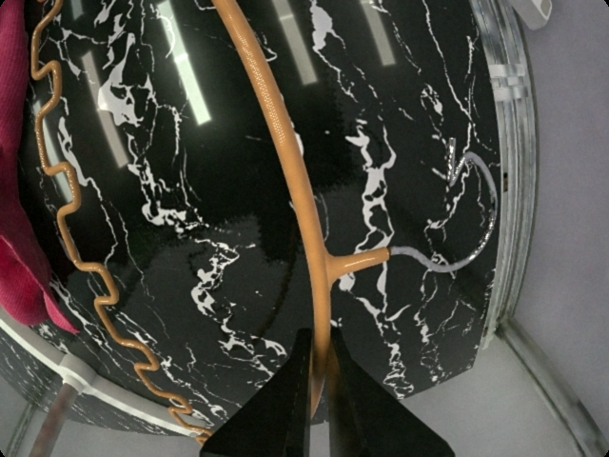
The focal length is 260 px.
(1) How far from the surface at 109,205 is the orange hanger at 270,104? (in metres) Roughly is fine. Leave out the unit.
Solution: 0.15
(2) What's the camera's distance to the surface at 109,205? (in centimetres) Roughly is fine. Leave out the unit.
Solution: 14
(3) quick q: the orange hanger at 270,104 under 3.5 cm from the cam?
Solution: No
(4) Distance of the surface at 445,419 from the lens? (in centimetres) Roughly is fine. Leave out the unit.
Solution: 24
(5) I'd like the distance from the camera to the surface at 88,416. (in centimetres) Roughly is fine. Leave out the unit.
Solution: 29
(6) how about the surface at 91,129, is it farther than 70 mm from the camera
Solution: Yes
